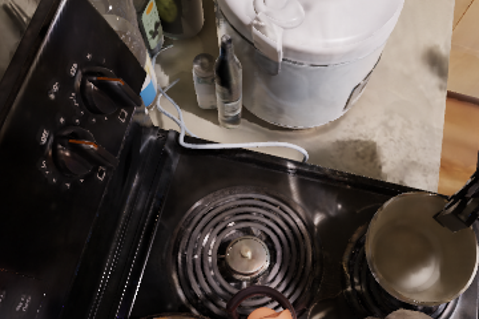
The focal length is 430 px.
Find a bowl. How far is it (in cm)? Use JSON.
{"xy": [414, 241], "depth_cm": 64.9}
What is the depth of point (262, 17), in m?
0.508
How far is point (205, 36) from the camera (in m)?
0.782
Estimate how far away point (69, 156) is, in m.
0.396
